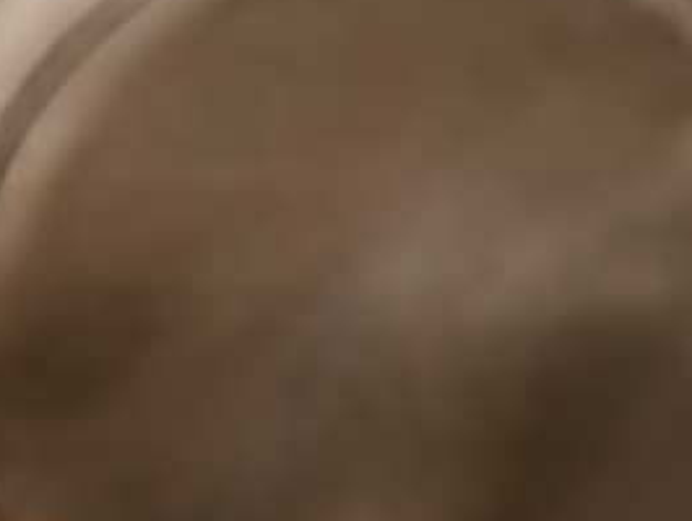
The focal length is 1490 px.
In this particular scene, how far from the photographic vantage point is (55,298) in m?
0.13

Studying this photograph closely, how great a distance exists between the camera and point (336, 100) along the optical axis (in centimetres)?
11.9

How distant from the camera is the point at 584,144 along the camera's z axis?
0.386 ft

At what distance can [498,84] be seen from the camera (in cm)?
11.7

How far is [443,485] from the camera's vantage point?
124mm

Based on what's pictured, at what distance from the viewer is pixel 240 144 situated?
0.12m

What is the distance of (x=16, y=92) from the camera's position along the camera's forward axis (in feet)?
0.40
